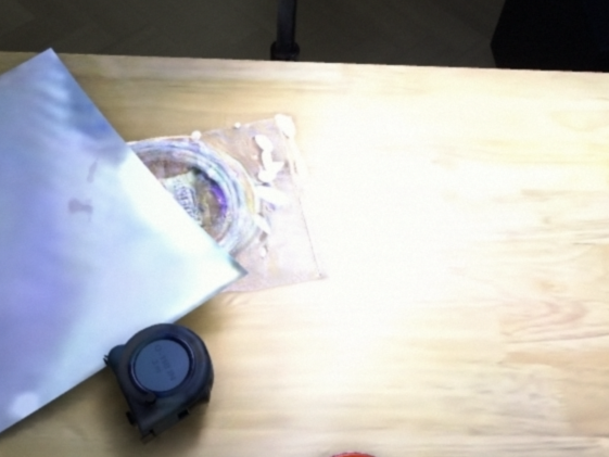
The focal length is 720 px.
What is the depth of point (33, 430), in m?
0.461
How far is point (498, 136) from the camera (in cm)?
61.1
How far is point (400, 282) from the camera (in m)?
0.530
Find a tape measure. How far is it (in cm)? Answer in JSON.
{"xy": [152, 360], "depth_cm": 45.3}
